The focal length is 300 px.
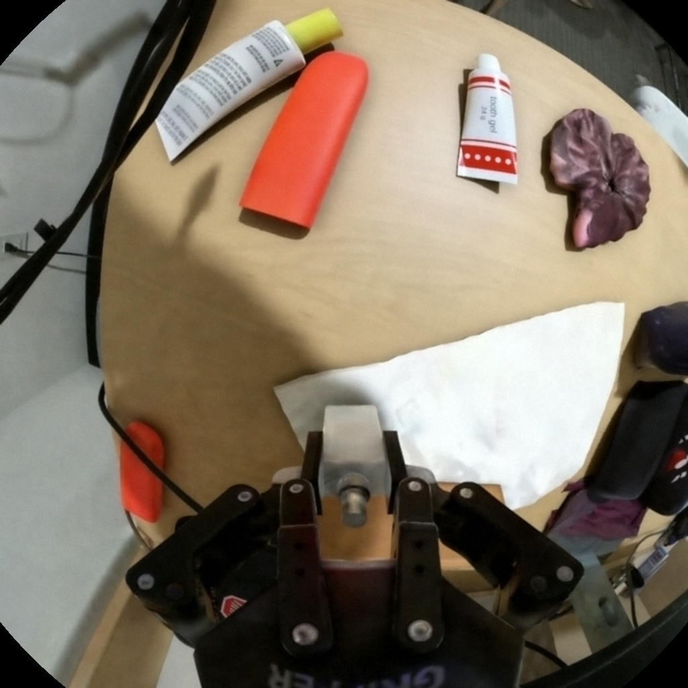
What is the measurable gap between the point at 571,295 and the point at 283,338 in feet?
0.65

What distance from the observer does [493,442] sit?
0.20 metres

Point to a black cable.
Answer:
[102, 392]

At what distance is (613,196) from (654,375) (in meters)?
0.19

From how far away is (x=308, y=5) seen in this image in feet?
0.36

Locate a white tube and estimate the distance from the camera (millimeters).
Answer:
[248,59], 105 millimeters

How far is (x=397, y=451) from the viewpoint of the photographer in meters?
0.13

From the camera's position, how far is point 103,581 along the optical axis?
1.010ft

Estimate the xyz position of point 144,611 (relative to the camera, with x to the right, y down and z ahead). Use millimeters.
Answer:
(-240, 322, 208)

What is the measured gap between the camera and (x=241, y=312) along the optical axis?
17.7 cm

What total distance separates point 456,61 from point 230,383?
26.0 centimetres

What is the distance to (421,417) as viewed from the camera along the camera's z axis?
19.5 centimetres

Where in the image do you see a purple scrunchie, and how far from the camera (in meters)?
[578, 145], 0.122 meters

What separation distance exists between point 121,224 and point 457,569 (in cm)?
45.1

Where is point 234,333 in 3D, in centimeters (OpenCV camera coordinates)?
(-6.8, -0.6, 18.1)

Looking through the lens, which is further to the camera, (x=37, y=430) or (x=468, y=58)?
(x=37, y=430)

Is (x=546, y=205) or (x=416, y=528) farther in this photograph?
(x=546, y=205)

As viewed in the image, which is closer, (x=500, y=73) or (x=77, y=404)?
(x=500, y=73)

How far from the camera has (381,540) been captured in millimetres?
167

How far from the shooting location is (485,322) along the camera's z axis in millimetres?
176
